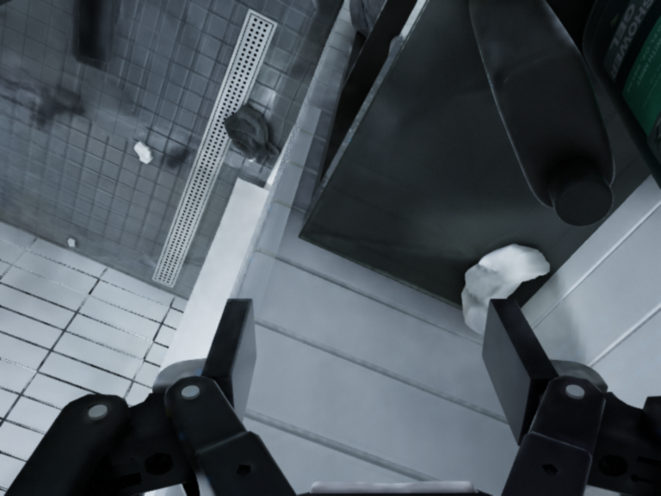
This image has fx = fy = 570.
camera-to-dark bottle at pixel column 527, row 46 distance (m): 0.247
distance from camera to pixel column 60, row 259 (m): 1.739
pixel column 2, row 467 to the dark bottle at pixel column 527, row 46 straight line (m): 1.429
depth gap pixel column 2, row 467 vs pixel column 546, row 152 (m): 1.003
